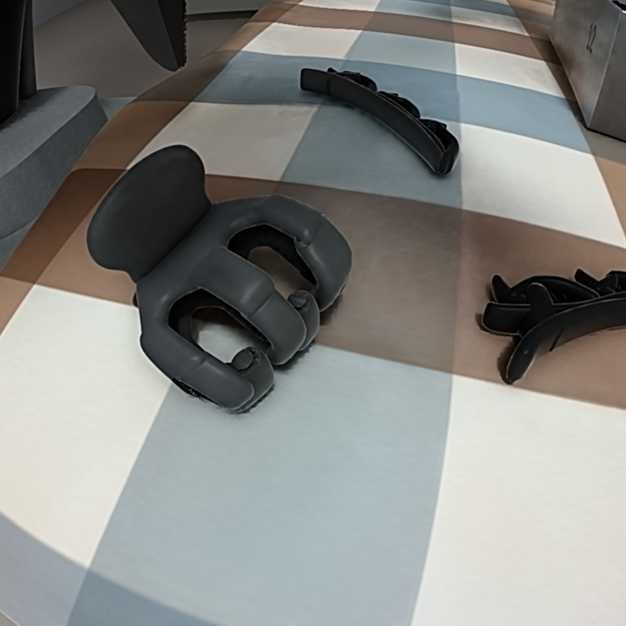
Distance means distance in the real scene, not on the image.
spatial distance point <460, 425> to point <345, 290> ... 47 mm
depth to the long black hair clip at <404, 116> ... 164 mm
closer: point <609, 65> or point <321, 460> ... Point <321, 460>
point <460, 425> range from camera ... 96 mm
